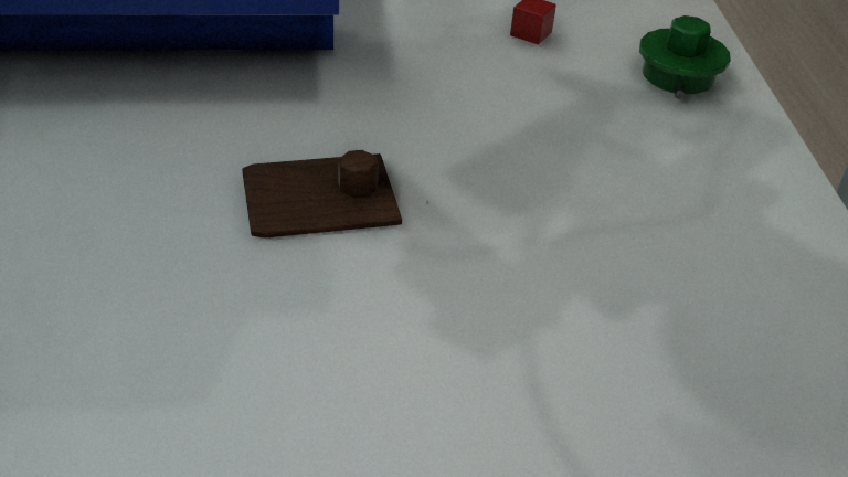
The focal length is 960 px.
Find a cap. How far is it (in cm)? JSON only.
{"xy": [667, 59], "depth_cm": 40.0}
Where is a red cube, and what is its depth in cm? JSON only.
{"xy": [523, 23], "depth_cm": 42.9}
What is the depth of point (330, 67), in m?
0.407
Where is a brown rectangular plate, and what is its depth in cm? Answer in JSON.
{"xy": [332, 195], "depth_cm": 33.2}
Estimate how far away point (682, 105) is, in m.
0.400
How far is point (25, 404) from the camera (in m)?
0.259
